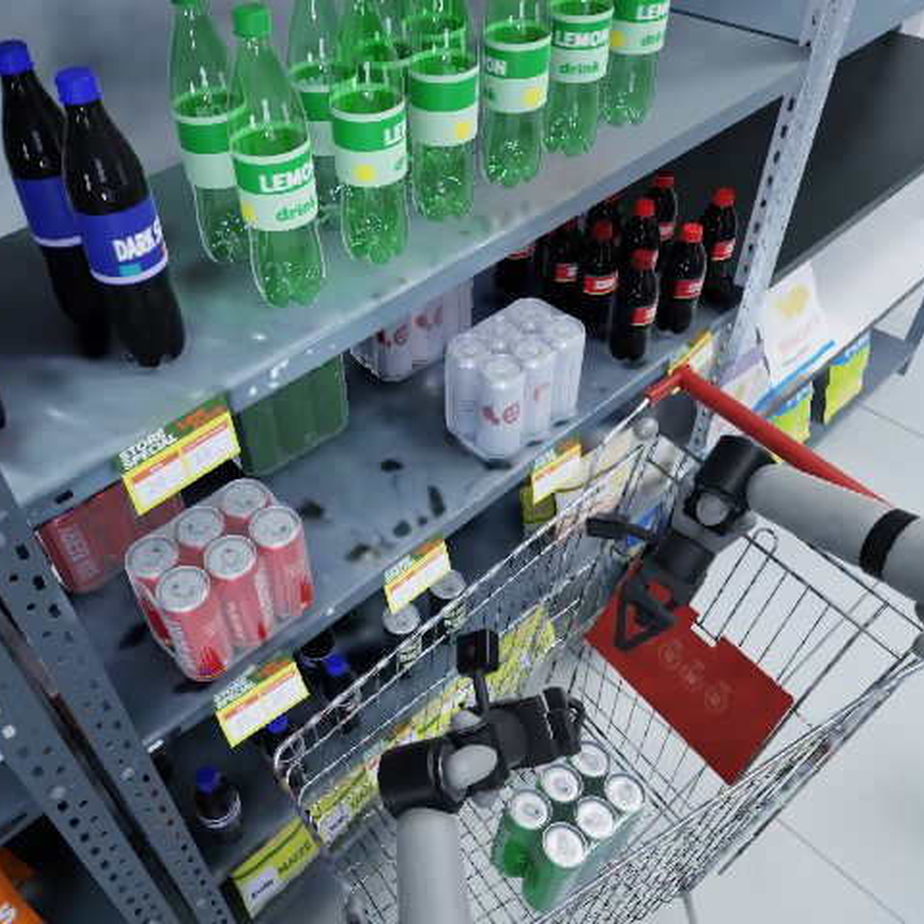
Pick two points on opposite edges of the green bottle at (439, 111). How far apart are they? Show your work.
Real size ≈ 6.2 cm
Endpoints: (410, 111), (476, 111)
Apparent size = 476 − 410 = 66 px
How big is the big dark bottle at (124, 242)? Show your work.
Real size ≈ 20.6 cm
Endpoints: (78, 104), (163, 357)
Apparent size = √((163 − 78)² + (357 − 104)²) = 267 px
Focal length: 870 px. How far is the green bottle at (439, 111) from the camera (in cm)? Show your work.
Distance from the camera = focal length × real size ÷ apparent size = 870 × 6.2 ÷ 66 = 81.7 cm
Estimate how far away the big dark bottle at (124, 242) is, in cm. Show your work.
Distance from the camera = focal length × real size ÷ apparent size = 870 × 20.6 ÷ 267 = 67.1 cm
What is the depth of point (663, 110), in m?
1.043
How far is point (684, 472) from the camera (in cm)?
165.2
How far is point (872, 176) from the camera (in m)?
1.642
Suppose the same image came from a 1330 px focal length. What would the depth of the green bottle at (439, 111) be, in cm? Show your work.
Distance from the camera = focal length × real size ÷ apparent size = 1330 × 6.2 ÷ 66 = 124.9 cm
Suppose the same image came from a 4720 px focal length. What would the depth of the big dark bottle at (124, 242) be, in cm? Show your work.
Distance from the camera = focal length × real size ÷ apparent size = 4720 × 20.6 ÷ 267 = 364.2 cm
